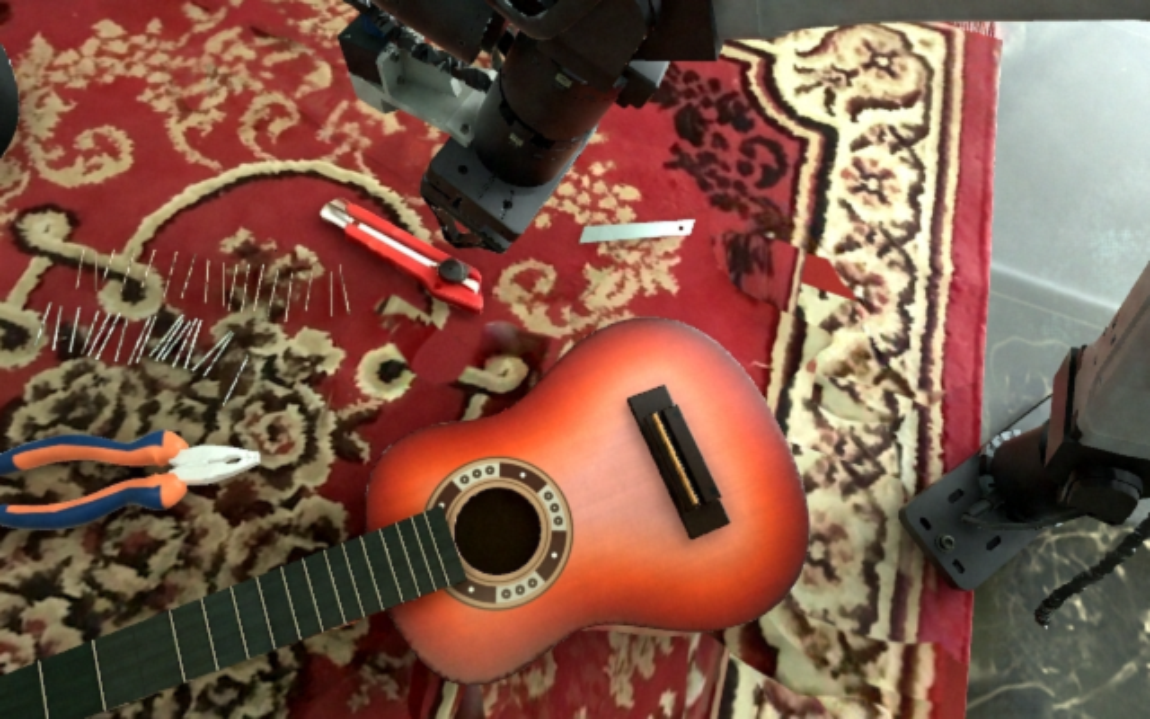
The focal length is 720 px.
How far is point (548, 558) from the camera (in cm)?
42.1
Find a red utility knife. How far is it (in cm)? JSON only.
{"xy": [442, 286], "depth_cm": 54.5}
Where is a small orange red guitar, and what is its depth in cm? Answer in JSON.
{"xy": [645, 432], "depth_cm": 45.5}
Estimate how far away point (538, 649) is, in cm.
40.2
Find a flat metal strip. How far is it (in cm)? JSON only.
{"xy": [651, 229], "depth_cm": 60.1}
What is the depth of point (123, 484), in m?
0.452
